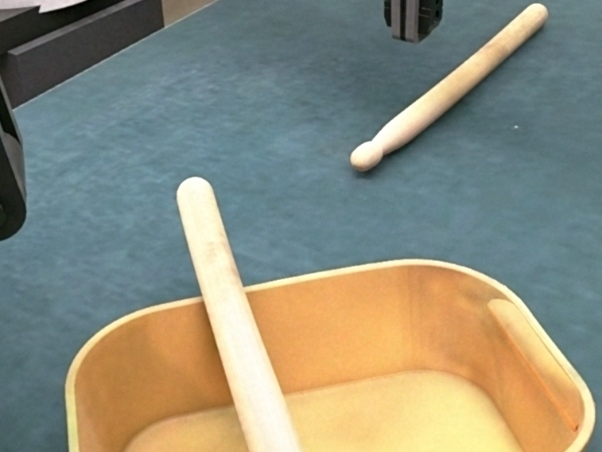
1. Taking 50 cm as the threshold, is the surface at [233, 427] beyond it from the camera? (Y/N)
N
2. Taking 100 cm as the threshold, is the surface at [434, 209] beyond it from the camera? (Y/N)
N
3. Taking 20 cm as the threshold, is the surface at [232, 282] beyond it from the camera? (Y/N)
Y
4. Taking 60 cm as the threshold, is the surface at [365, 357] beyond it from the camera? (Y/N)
N
